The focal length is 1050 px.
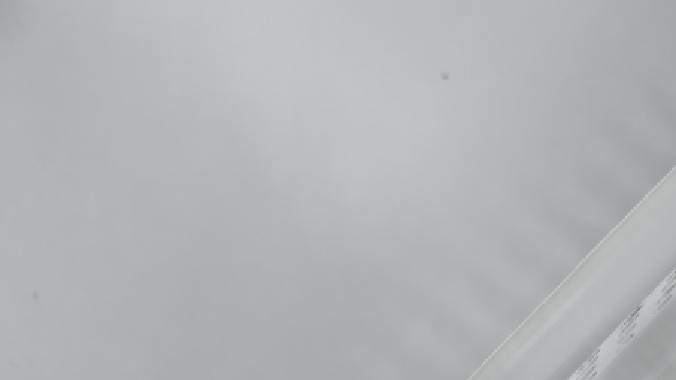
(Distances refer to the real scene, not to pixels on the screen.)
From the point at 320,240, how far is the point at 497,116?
50 millimetres

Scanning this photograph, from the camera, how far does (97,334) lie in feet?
0.791

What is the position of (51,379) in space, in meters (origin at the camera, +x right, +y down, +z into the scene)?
(-0.066, 0.043, 0.240)

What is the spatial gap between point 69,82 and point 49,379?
70 mm

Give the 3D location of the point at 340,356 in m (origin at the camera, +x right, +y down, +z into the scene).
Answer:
(0.001, 0.038, 0.236)

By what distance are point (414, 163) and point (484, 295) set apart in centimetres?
3.4

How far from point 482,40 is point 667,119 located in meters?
0.046

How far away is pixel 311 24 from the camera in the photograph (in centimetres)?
24.8

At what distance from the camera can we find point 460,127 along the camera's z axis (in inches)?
9.52

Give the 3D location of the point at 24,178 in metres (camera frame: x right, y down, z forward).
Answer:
(-0.074, -0.003, 0.248)

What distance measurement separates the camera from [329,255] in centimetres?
24.0

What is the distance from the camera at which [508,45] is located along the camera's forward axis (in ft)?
0.800

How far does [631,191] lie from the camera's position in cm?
23.7

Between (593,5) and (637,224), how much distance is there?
107 mm

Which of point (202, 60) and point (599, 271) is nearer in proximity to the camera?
point (599, 271)

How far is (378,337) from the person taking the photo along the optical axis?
237 millimetres

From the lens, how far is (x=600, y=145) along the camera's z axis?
0.239m

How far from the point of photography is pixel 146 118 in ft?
0.812

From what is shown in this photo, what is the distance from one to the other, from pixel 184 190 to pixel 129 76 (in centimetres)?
3.1

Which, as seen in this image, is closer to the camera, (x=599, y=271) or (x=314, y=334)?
(x=599, y=271)
